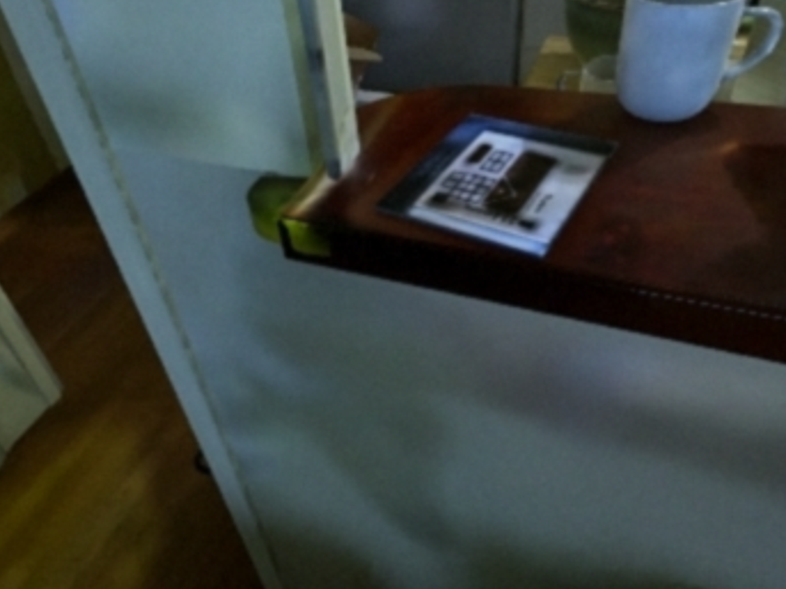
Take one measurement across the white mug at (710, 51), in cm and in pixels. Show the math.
Physical size ≈ 11.8 cm
Opposite edges: (621, 39), (762, 59)
Apparent size = √((762 − 621)² + (59 − 39)²) = 142 px
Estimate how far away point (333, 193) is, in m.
0.50
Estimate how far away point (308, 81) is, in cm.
48.9
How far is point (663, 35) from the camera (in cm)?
47.3
